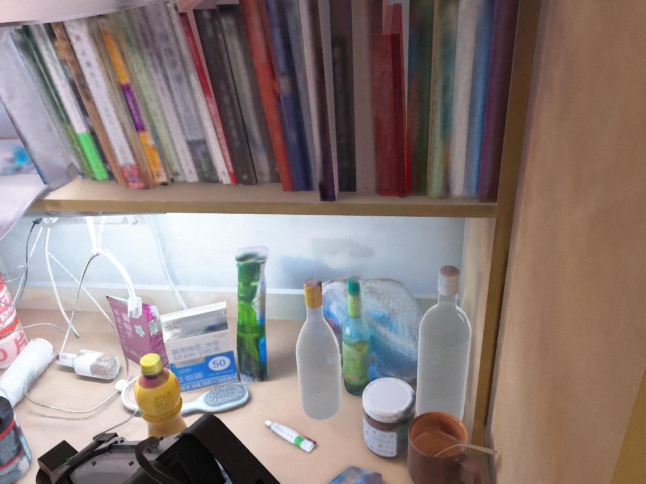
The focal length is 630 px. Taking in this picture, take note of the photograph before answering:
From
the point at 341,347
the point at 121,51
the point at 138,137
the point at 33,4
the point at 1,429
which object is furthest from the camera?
the point at 341,347

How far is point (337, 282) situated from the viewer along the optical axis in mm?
1109

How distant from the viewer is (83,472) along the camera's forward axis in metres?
0.632

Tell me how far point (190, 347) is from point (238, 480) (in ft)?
2.071

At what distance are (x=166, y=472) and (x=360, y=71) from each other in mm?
480

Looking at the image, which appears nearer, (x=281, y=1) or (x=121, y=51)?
(x=281, y=1)

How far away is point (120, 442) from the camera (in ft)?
2.124

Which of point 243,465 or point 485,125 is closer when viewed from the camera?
point 243,465

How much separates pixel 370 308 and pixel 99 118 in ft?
1.782

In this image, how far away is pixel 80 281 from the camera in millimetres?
1139

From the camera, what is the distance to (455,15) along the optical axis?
686mm

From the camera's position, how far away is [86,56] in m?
0.778

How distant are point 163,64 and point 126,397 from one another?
0.642 m

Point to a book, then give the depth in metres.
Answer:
[472, 164], 0.777 metres

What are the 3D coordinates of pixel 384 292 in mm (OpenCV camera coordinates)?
(106, 86, 1091)

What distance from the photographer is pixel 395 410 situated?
0.978 meters

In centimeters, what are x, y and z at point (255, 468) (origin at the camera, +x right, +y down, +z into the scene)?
(-5.7, 19.1, 53.3)

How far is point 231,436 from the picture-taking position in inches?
21.40

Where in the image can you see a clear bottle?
(318, 384)
